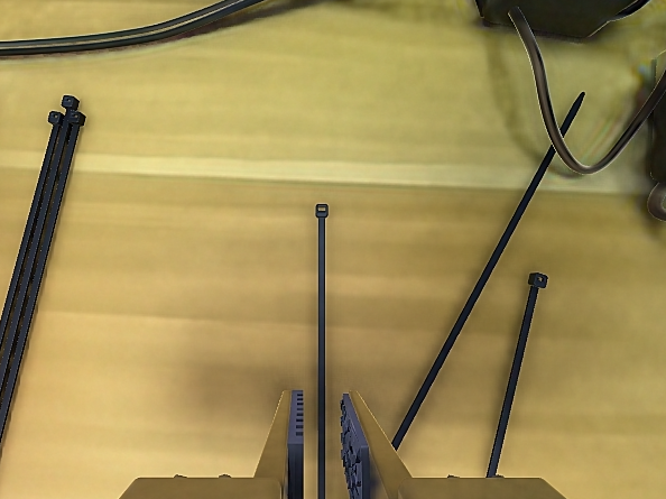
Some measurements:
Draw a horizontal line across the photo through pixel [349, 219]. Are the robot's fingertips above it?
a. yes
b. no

b.

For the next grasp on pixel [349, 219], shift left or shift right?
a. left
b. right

b.

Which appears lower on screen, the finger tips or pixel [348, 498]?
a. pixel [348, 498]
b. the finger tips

a.

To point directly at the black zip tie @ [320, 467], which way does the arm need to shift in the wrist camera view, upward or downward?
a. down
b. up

a.

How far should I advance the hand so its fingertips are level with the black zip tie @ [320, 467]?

0.8cm.

